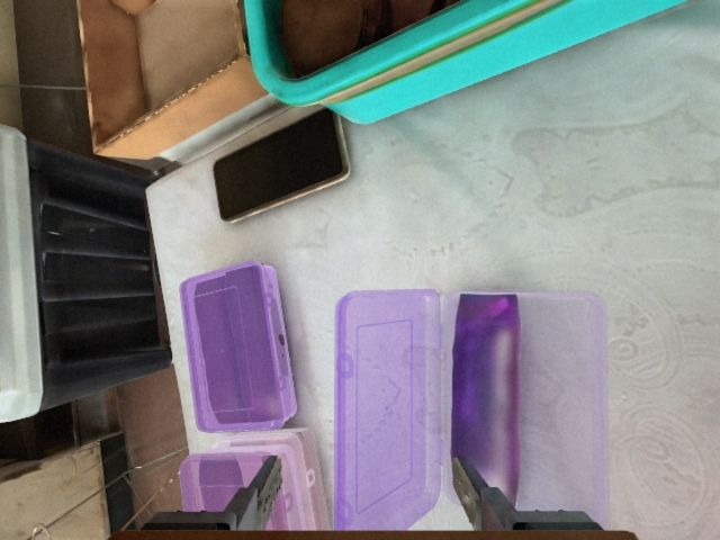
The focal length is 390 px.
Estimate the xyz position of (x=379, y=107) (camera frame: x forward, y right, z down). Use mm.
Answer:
(314, 16, -132)

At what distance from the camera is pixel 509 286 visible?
0.293 meters

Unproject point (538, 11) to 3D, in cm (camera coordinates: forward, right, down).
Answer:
(23.0, 10.5, -15.3)

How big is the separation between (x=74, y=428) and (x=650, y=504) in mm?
1721

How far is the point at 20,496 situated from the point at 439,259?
1561 mm

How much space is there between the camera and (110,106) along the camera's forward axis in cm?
45.1

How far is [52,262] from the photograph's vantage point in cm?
101.5

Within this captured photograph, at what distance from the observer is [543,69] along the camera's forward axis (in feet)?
0.938

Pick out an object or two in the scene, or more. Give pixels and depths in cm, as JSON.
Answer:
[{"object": "black phone", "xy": [296, 169], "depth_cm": 36.7}, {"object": "shiny purple packet", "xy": [475, 437], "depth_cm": 27.1}]

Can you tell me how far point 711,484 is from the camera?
0.790 feet

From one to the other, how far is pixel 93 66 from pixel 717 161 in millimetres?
586

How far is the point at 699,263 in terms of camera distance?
0.246 metres

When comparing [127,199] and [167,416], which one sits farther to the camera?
[167,416]

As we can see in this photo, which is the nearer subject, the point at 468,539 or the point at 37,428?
the point at 468,539

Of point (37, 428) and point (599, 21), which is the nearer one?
point (599, 21)

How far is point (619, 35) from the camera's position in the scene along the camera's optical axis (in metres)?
0.266

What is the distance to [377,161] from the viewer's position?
0.343 m

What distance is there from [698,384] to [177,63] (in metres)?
0.587
